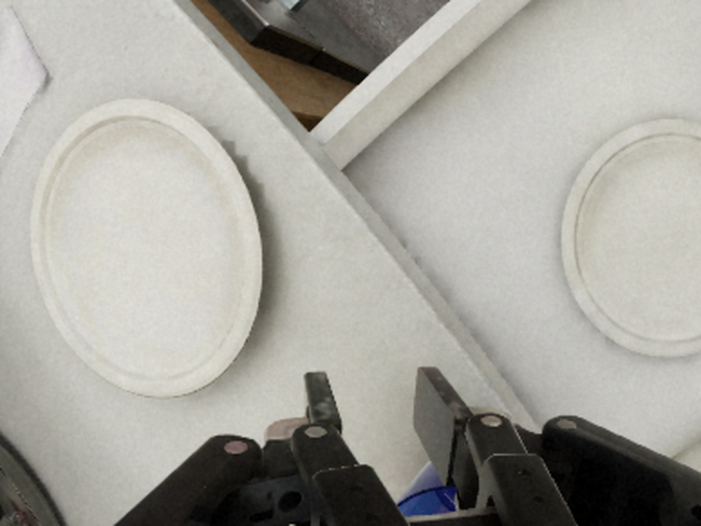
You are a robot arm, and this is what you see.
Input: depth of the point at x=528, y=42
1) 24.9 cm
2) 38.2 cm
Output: 2
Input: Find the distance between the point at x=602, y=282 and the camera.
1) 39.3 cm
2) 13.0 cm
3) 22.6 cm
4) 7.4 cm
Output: 1
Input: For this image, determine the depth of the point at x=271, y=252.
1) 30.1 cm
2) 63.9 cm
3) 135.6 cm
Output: 1
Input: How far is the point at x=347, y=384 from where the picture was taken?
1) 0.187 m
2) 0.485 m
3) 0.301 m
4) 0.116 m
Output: 3
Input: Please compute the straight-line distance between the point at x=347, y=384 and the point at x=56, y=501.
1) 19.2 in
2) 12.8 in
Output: 2
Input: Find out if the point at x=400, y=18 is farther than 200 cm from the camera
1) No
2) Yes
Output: 1
